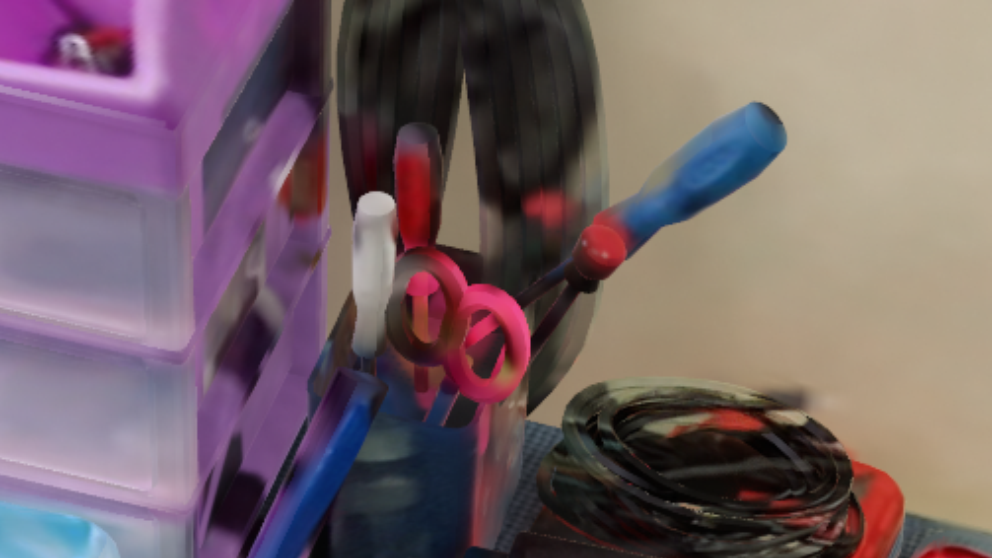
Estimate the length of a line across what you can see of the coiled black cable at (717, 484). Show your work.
Actual size ≈ 11.1 cm
Opposite edges: (562, 416), (861, 548)
Size in pixels = √((861 - 562)² + (548 - 416)²) = 327 px
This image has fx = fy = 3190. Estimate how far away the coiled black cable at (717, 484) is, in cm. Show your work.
Distance = focal length × actual size / size in pixels = 3190 × 11.1 / 327 = 108.3 cm
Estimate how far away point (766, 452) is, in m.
1.096
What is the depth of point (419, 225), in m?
1.034
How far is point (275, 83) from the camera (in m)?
1.041
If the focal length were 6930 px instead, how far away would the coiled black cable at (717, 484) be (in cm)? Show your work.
Distance = focal length × actual size / size in pixels = 6930 × 11.1 / 327 = 235.2 cm
